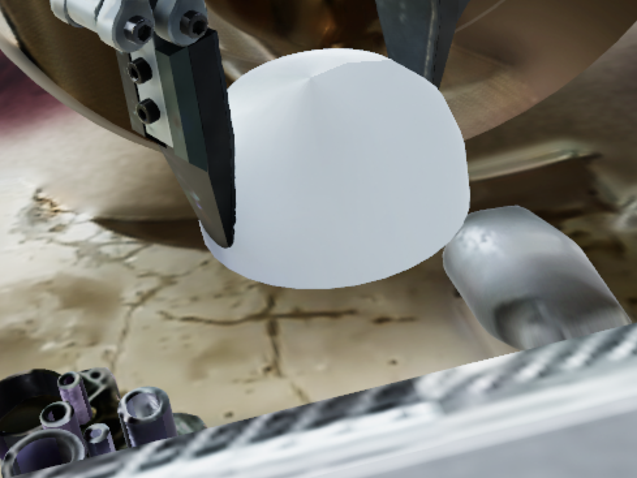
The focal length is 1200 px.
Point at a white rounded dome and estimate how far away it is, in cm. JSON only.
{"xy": [319, 181], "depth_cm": 26.0}
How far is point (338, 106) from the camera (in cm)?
26.8
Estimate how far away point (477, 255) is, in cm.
46.8
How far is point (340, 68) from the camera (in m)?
0.281
